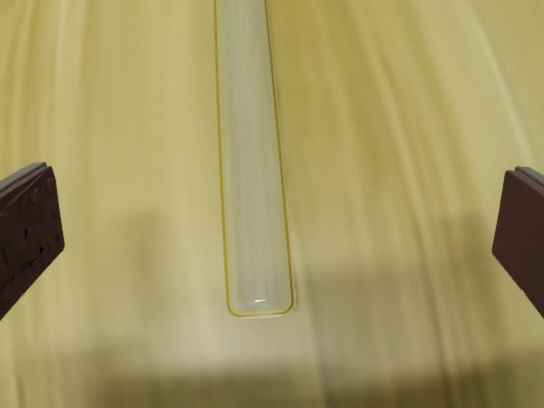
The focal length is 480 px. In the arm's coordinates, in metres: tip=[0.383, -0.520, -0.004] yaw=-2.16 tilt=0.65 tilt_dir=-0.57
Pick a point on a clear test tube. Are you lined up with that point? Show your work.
Clear test tube: pixel (254, 277)
Where the gripper would land, going straight down: (282, 245)
Offset right in the image ≈ -0.008 m
Offset up in the image ≈ -0.010 m
Image right, in the arm's axes = (cos(yaw), sin(yaw)) = (cos(-2.16), sin(-2.16)) = (-0.556, -0.831)
Image up, in the arm's axes = (-sin(yaw), cos(yaw)) = (0.831, -0.556)
Move = offset right * image right + offset up * image up = -0.008 * (-0.556, -0.831) + (-0.010) * (0.831, -0.556) = (-0.004, 0.012) m
Target = tip + move = (0.383, -0.520) + (-0.004, 0.012) = (0.379, -0.508) m
Distance to move = sqrt((-0.004)^2 + 0.012^2) = 0.013 m
Lined up (within 0.02 m)? 0.013 < 0.02, so yes
